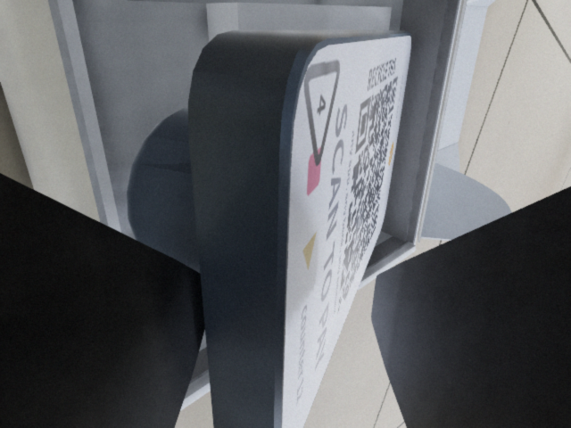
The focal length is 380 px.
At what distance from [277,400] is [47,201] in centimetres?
6.2

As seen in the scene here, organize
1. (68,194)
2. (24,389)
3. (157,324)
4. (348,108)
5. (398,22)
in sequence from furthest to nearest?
(398,22) → (68,194) → (348,108) → (157,324) → (24,389)

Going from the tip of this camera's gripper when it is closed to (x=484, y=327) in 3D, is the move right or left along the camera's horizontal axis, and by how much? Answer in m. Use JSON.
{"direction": "right", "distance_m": 0.019}

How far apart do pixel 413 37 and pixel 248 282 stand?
152 mm

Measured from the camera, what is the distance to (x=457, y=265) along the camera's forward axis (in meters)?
0.043

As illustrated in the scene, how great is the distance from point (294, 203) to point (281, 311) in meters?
0.019

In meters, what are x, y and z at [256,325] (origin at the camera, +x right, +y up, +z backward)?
(-0.005, -0.020, -0.068)

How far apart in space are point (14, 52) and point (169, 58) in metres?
0.062

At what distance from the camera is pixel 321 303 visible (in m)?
0.094

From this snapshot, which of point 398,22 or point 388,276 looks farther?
point 398,22

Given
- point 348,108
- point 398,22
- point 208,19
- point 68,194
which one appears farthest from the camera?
point 398,22

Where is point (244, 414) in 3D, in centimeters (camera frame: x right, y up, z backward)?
(-0.9, -4.2, -8.1)

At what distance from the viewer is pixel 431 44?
0.543 feet

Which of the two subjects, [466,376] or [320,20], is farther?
[320,20]

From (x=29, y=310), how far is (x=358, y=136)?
82mm

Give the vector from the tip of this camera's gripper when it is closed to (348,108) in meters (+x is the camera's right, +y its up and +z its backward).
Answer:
(0.012, 0.039, 0.000)

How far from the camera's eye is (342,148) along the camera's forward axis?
0.083m

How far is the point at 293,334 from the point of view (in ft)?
0.242

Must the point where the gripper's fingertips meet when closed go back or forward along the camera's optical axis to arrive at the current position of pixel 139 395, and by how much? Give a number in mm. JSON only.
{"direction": "back", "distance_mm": 33}

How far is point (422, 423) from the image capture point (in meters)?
0.054

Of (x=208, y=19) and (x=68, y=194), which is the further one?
(x=208, y=19)

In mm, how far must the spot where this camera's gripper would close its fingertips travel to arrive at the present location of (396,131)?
127

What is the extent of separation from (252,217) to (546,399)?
0.135 feet

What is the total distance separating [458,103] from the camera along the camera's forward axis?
0.357 meters

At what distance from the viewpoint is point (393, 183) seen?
20.1 cm

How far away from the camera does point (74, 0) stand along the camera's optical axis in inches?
4.88

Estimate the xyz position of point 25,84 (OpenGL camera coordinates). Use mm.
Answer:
(-68, 34, -100)
